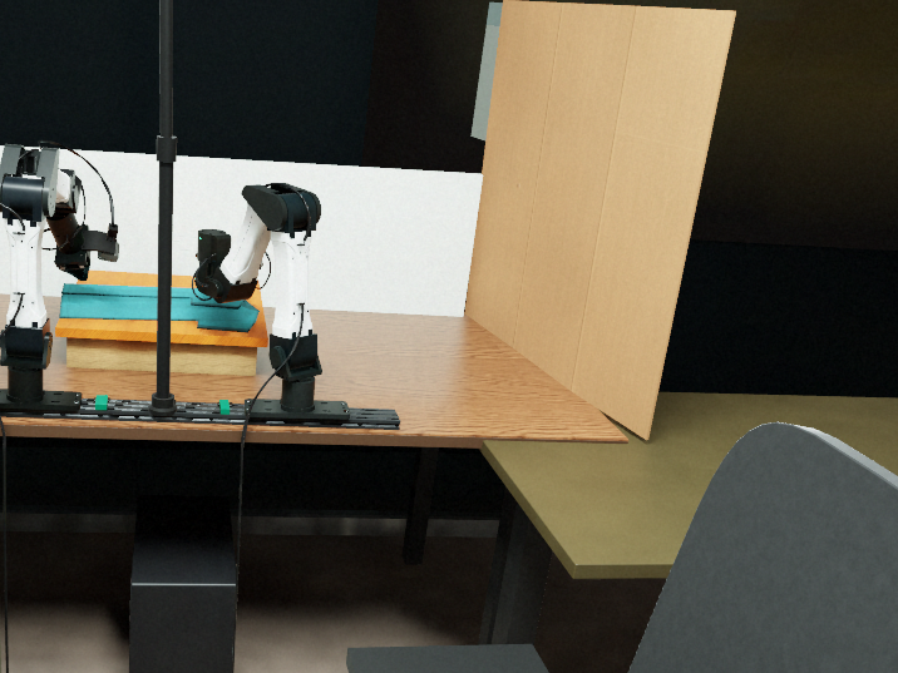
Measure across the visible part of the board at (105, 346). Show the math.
True span ≈ 10.4 cm
Edges: (105, 369), (106, 319)
Apparent span = √((106 − 105)² + (369 − 319)²) = 50 px
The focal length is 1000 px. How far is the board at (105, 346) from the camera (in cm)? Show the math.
Distance from the camera = focal length × true span ÷ apparent span = 1000 × 10.4 ÷ 50 = 208.0 cm
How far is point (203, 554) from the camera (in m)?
2.166
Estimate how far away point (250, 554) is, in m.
2.881
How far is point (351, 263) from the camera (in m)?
2.610
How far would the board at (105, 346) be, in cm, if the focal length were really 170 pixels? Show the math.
Distance from the camera = focal length × true span ÷ apparent span = 170 × 10.4 ÷ 50 = 35.4 cm
